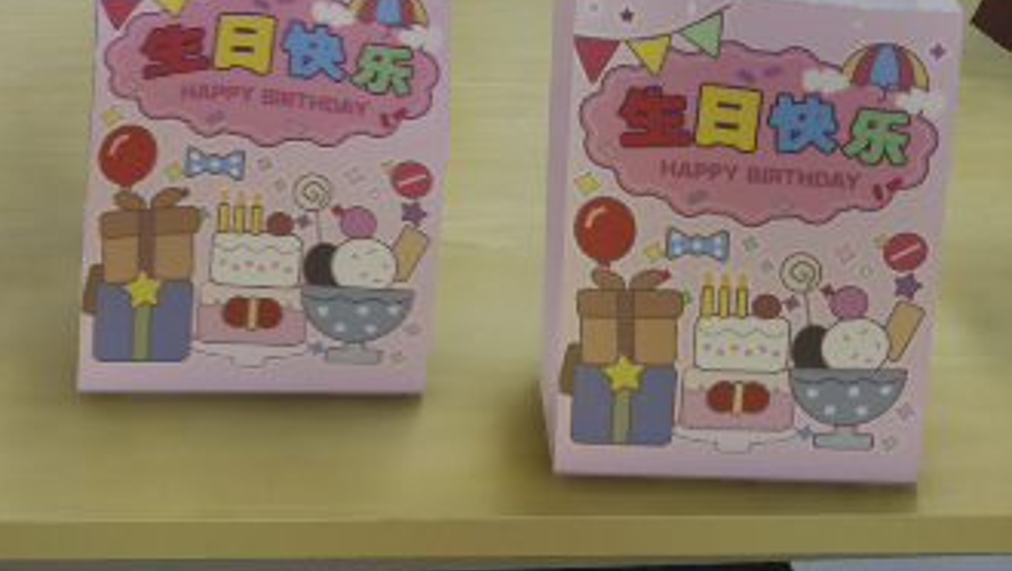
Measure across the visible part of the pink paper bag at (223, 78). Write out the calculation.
Actual span ≈ 14.8 cm
Edge pixels: (92, 73), (450, 88)
Apparent span = √((450 - 92)² + (88 - 73)²) = 358 px
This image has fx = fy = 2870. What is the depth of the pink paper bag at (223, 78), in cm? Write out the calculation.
Distance = focal length × actual span / apparent span = 2870 × 14.8 / 358 = 118.6 cm
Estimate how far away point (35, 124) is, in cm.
147.2
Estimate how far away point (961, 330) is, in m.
1.301
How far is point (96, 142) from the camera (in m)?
1.189
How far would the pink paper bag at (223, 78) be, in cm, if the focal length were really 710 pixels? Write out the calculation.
Distance = focal length × actual span / apparent span = 710 × 14.8 / 358 = 29.4 cm
